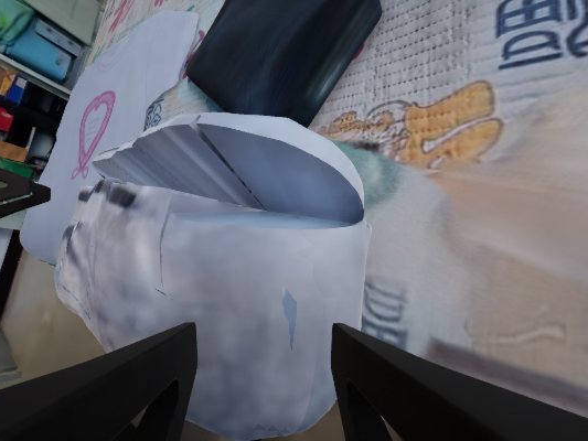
camera to the point at [201, 346] distance pls
I need it in inches.

4.5 in

Estimate the camera's range to the point at [108, 311]. I need it in inches.

5.1 in

Say the depth of the point at [81, 255]. I need it in inches.

6.4 in

Camera distance of the point at [519, 68] (inches)?

7.6 in

Work out which of the point at [490, 47] and the point at [324, 193] is closer to the camera.

the point at [324, 193]

From this vantage point, how far off is the point at [380, 169] (inches)?

8.9 in

In the actual world, the point at [519, 68] is how far from the point at [324, 193] (inches)?

6.9 in

